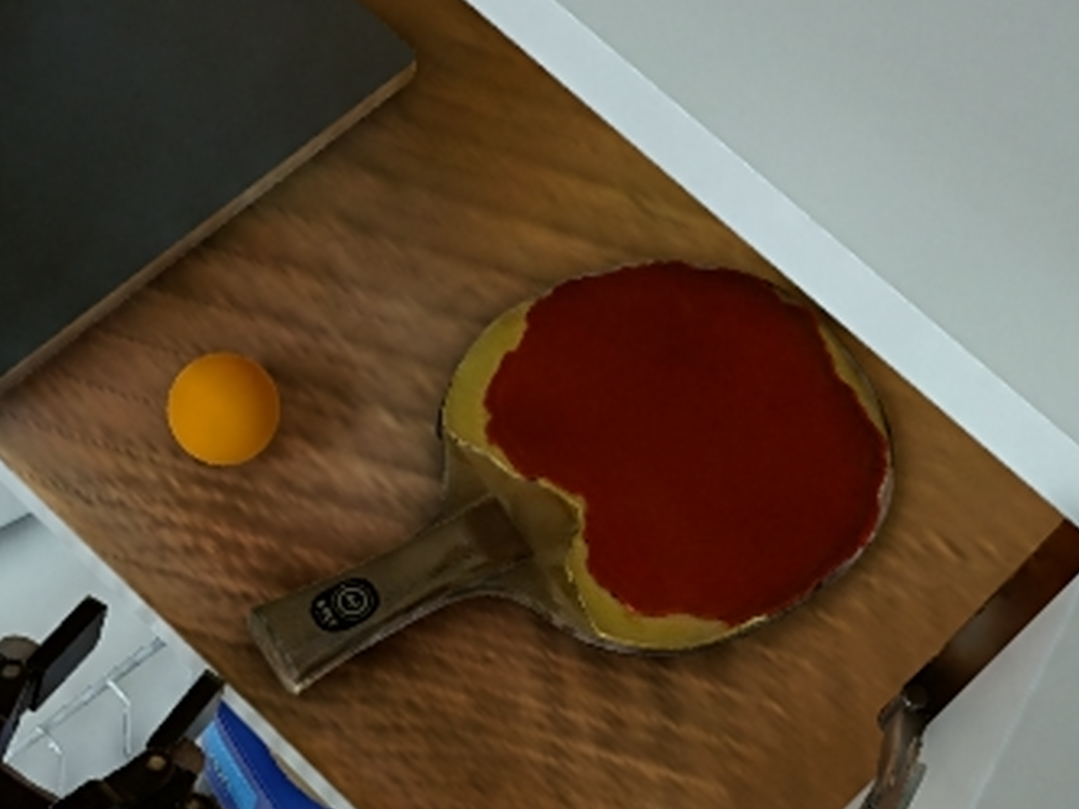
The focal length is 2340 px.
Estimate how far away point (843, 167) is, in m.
0.393
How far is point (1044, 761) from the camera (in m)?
0.357
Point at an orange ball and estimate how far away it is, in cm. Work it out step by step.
Position in the image: (229, 414)
Edge pixels: (169, 409), (278, 409)
Apparent size = 278 - 169 = 109 px
Actual size ≈ 3.9 cm
Depth = focal length · actual size / apparent size = 2340 · 3.9 / 109 = 83.7 cm
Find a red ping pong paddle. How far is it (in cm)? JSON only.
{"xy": [713, 479], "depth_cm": 84.9}
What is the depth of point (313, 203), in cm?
89.3
